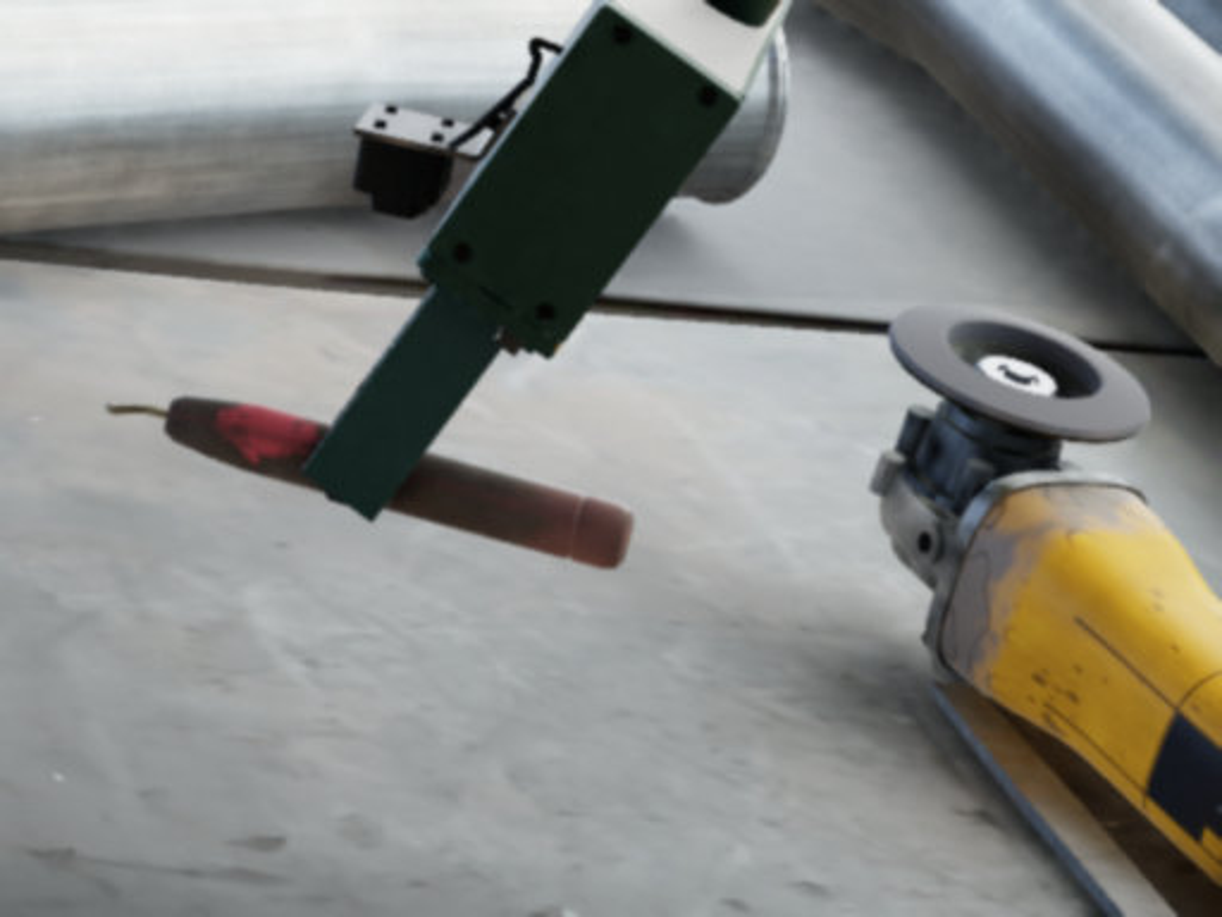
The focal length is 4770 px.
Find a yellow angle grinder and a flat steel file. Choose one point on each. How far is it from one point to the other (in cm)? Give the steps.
Yellow angle grinder: at (970, 476), depth ≈ 161.3 cm
Flat steel file: at (1063, 810), depth ≈ 153.9 cm
Gap in the image plane ≈ 11.0 cm
Depth gap = 161.3 - 153.9 = 7.4 cm
Distance = √(gap in the image plane² + depth gap²) = √(11.0² + 7.4²) = 13.3 cm
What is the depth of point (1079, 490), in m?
1.598
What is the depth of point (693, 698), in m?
1.568
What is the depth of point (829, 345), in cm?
195.3
